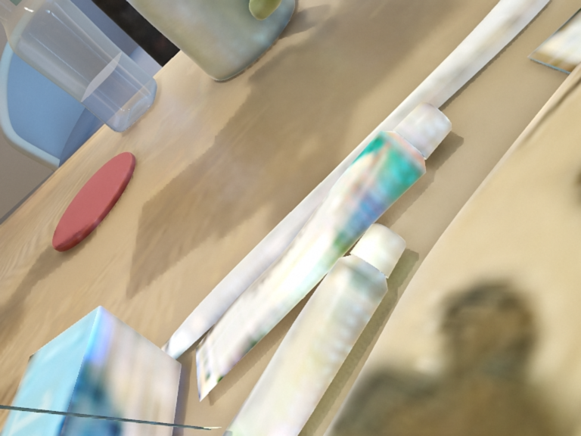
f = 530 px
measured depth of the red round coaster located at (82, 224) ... 37.6 cm.
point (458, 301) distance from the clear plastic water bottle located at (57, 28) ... 39.1 cm.
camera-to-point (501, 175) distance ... 13.7 cm.
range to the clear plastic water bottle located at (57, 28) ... 40.5 cm.
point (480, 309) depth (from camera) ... 11.2 cm.
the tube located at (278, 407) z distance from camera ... 14.1 cm.
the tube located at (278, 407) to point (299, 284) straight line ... 4.0 cm.
